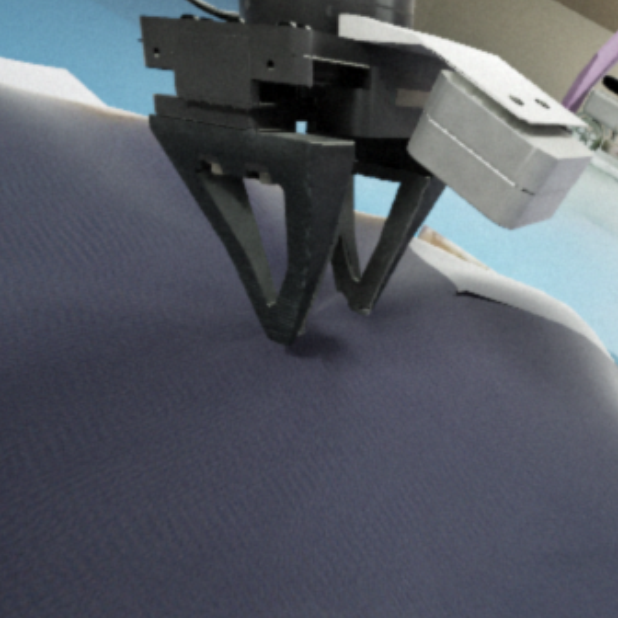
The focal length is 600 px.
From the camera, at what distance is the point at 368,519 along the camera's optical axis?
204 mm

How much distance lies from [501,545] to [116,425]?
0.459ft

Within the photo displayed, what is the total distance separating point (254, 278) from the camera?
23.3cm

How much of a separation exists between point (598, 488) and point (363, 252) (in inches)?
8.03

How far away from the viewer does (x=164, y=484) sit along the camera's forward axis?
0.617 feet

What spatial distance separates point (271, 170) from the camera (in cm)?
19.5

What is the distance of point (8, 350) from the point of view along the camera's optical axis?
20.9 cm

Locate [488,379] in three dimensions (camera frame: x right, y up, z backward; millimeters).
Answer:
(89, -36, -279)

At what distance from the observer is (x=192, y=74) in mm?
199

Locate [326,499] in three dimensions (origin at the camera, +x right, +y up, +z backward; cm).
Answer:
(0.7, -6.9, -20.4)

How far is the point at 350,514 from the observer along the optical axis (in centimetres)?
20.3

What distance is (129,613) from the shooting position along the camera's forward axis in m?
0.157

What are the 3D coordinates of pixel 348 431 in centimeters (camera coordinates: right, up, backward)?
(1.7, -5.0, -23.0)

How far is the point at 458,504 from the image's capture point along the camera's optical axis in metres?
0.217

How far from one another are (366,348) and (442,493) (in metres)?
0.081
